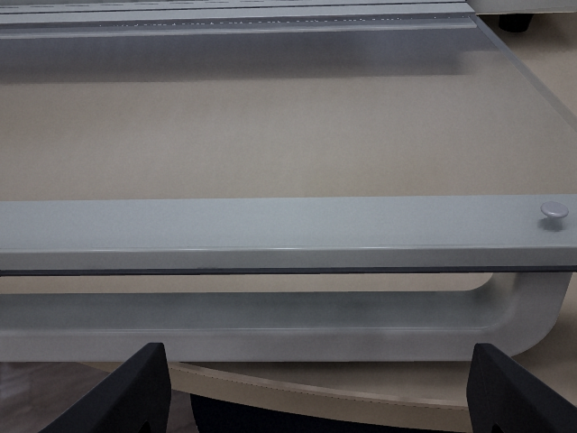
**Question:** The spot at (132, 348) is how far from the camera? Use a full sentence.
**Answer:** From where the picture was taken, the spot at (132, 348) is about 15.3 centimeters away.

**Question:** I'm trying to figure out how much farther back the spot at (37, 4) is than the spot at (517, 379). Any idea? Use a full sentence.
**Answer:** The difference in camera distance, the spot at (37, 4) minus the spot at (517, 379), is 23.2 centimeters.

**Question:** How far is the spot at (524, 430) from me, looking through this camera? Use a full sentence.
**Answer:** From where the picture was taken, the spot at (524, 430) is about 8.3 centimeters away.

**Question:** Looking at this photo, what's the depth of the spot at (338, 349)? Use a full sentence.
**Answer:** The camera depth at the spot at (338, 349) is 15.2 centimeters.

